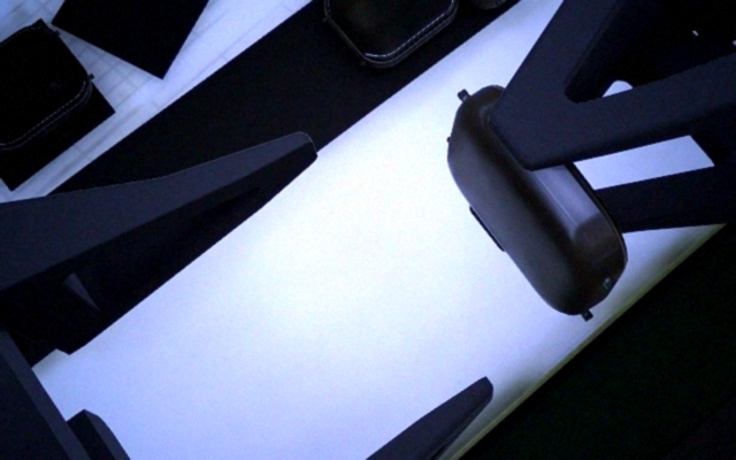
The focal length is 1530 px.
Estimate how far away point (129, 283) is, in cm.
34.4
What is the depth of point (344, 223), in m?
0.611
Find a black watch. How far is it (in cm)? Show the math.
Position in the image: (585, 267)
Endpoints: (461, 104), (607, 296)
Size in the image = sqrt((607 - 461)^2 + (296 - 104)^2) = 241 px
True size ≈ 5.0 cm
Distance = focal length * true size / size in the image = 1530 * 5.0 / 241 = 31.7 cm
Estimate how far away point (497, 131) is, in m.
0.308
